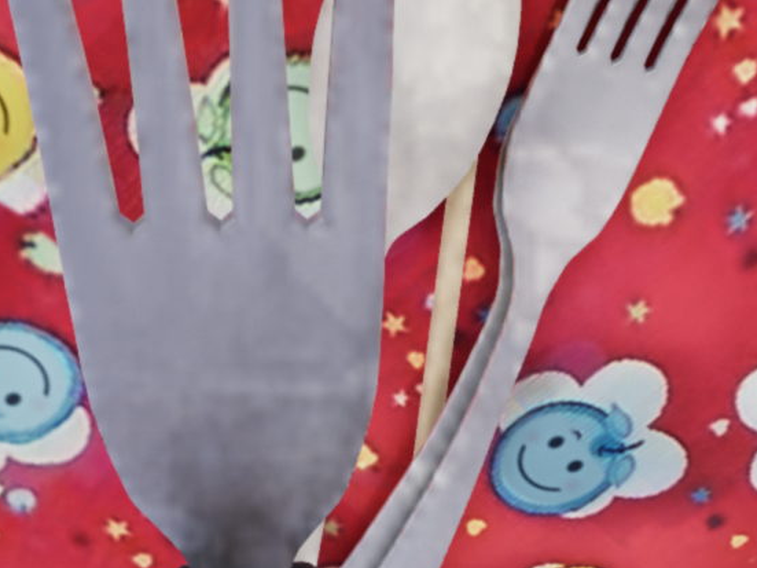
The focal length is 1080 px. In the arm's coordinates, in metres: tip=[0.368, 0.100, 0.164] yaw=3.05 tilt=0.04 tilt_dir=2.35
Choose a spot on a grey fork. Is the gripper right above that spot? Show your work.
Grey fork: pixel (565, 208)
Going straight down, the gripper lands at: (233, 213)
Error right in the picture ~ 0.057 m
Error up in the picture ~ 0.003 m
Picture right, in the arm's axes = (cos(yaw), sin(yaw)) = (cos(3.05), sin(3.05)) = (-0.996, 0.091)
Picture up, in the arm's axes = (-sin(yaw), cos(yaw)) = (-0.091, -0.996)
Move = error right * picture right + error up * picture up = 0.057 * (-0.996, 0.091) + 0.003 * (-0.091, -0.996) = (-0.057, 0.002) m
New position = tip + move = (0.368, 0.100) + (-0.057, 0.002) = (0.311, 0.102) m
Length of the move = sqrt((-0.057)**2 + 0.002**2) = 0.057 m
Lined up (within 0.02 m)? 0.057 >= 0.02, so no
